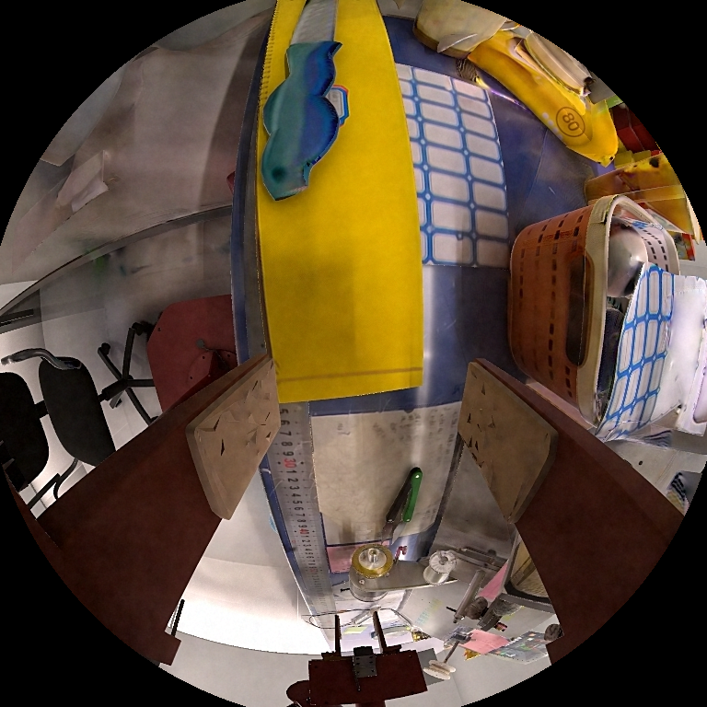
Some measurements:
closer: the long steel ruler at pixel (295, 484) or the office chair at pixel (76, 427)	The long steel ruler.
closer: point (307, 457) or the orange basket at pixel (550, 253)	The orange basket at pixel (550, 253).
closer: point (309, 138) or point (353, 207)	Point (309, 138).
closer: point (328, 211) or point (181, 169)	Point (328, 211).
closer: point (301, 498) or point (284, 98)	Point (284, 98).
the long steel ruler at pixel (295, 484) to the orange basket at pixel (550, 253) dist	26.6 centimetres.
